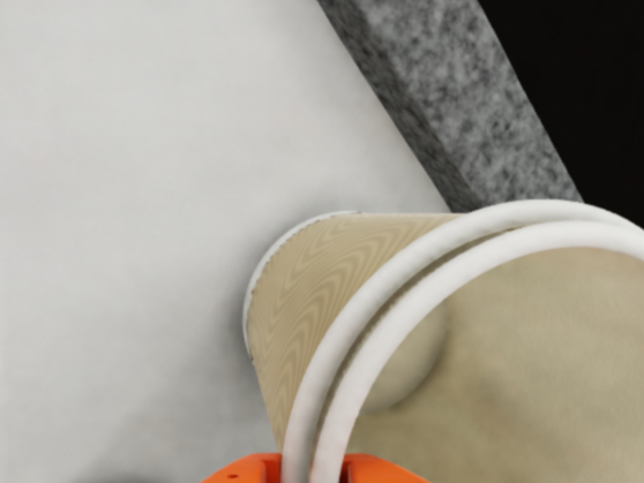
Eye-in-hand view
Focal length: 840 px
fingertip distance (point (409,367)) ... 8 centimeters
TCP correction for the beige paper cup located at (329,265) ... left by 1 centimeter, up by 3 centimeters
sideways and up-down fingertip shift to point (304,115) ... left by 2 centimeters, up by 5 centimeters
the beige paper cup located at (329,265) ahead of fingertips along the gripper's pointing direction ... 3 centimeters
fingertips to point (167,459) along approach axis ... 7 centimeters
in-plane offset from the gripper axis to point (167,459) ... left by 5 centimeters, down by 3 centimeters
